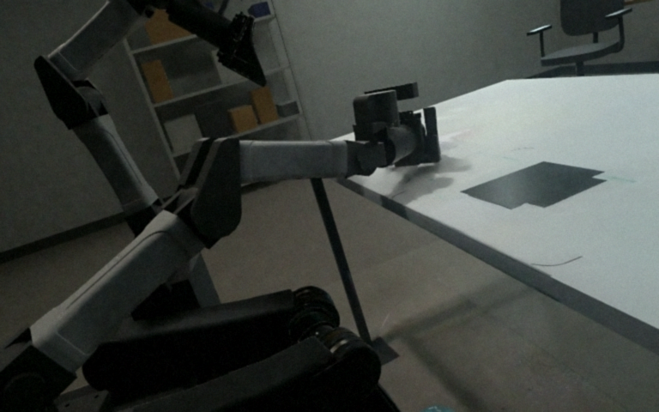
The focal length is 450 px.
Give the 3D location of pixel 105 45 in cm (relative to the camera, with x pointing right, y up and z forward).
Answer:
(-40.7, 29.1, 81.0)

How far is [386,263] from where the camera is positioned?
6.879ft

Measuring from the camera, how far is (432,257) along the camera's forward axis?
2.041 m

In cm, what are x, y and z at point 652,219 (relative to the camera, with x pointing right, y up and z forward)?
(34.2, -1.4, 47.1)

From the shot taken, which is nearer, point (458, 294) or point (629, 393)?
point (629, 393)

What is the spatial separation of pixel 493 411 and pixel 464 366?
189 millimetres

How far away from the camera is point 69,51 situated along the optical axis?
2.642 feet

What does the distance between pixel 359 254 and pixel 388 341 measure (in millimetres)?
733

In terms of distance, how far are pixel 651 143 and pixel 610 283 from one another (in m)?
0.388

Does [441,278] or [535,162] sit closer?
[535,162]

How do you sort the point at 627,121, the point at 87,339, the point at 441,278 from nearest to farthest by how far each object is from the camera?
1. the point at 87,339
2. the point at 627,121
3. the point at 441,278

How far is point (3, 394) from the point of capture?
1.457 feet

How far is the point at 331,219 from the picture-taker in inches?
54.77

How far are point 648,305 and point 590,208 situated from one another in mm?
196

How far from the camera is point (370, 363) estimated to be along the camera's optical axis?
0.739m

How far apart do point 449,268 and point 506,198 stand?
1355mm

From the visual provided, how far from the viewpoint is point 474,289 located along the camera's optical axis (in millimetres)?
1720

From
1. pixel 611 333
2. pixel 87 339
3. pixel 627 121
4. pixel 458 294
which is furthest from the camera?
pixel 458 294

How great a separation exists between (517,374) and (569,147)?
2.649 ft

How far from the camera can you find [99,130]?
85.0cm

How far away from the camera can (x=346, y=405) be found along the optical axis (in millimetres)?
731

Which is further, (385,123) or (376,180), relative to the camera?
(376,180)

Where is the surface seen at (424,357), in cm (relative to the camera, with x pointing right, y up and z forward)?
(30.8, -49.2, 144.7)
